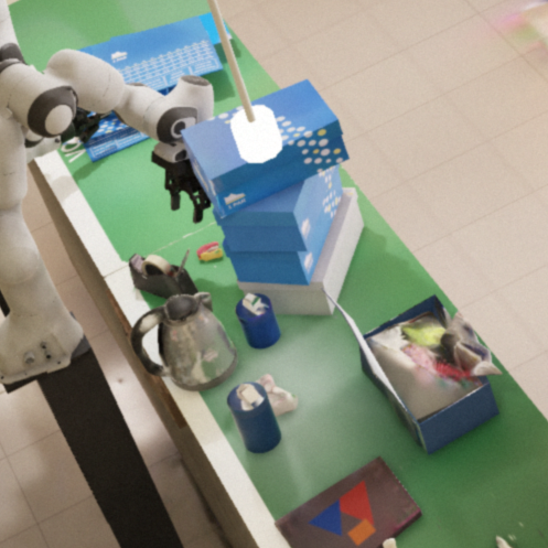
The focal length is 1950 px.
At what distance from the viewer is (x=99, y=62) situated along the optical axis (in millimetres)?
4068

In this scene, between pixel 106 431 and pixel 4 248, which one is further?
pixel 106 431

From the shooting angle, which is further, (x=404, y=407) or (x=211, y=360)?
(x=211, y=360)

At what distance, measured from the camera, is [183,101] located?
428.6 cm

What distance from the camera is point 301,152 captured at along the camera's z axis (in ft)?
13.503

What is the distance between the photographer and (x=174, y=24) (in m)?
5.197

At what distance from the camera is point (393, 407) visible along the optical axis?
411.2cm

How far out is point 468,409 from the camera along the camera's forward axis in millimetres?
3983

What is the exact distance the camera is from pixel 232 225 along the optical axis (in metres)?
4.185

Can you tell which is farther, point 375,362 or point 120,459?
point 120,459

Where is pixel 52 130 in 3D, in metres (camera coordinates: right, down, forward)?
(-0.450, -0.291, 3.952)

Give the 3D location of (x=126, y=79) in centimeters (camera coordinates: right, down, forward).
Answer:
(-38.2, -50.2, 504.0)

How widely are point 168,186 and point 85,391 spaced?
510 mm

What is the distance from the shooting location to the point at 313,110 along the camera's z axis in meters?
4.142

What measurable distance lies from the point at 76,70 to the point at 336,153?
58.5 centimetres

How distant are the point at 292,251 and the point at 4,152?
0.667 meters

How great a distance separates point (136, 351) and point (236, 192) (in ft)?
1.407
